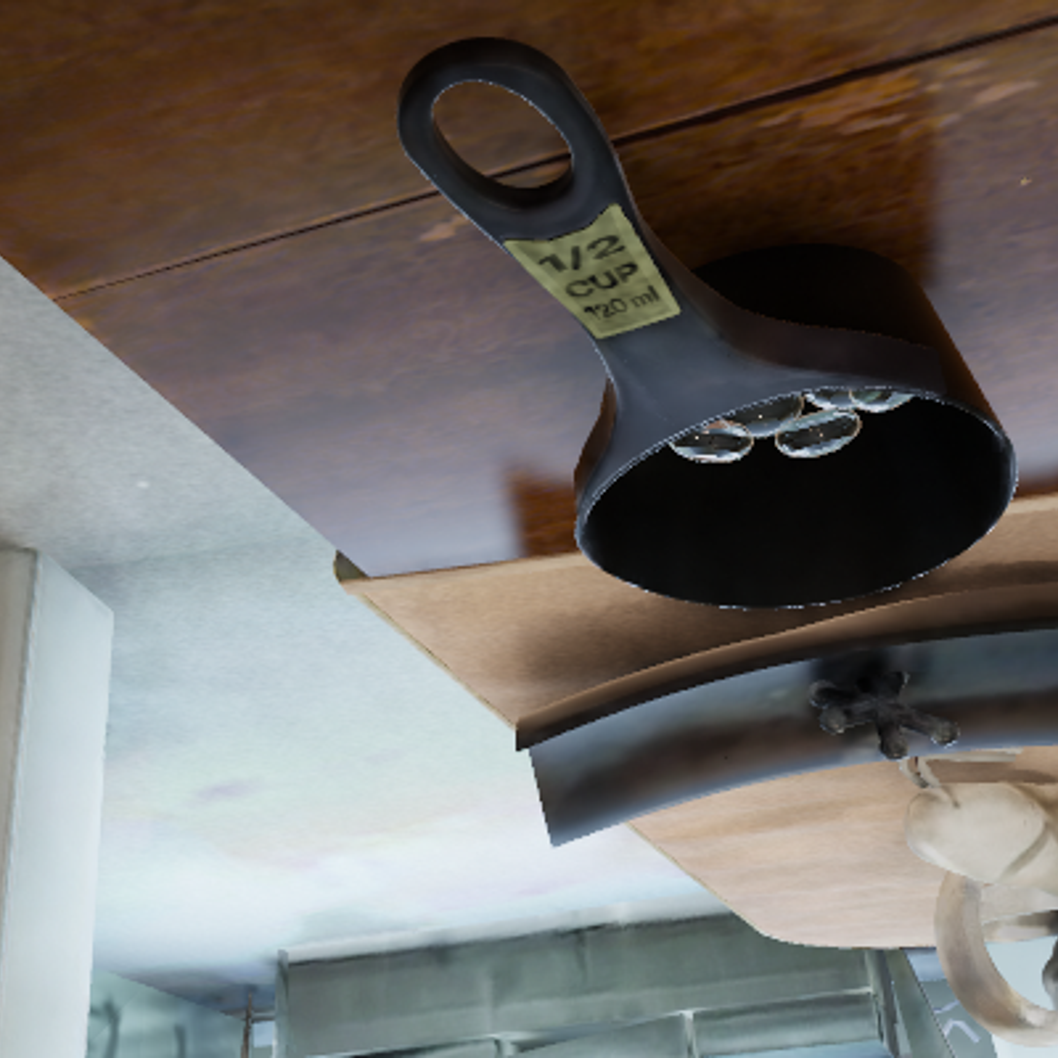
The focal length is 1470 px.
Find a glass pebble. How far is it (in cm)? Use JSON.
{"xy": [818, 427], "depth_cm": 29.6}
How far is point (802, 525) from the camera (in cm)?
31.4
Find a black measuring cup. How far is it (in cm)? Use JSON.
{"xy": [911, 482], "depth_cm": 30.2}
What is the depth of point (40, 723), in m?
1.969
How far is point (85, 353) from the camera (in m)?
1.621
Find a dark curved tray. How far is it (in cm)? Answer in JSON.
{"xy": [755, 720], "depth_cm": 44.4}
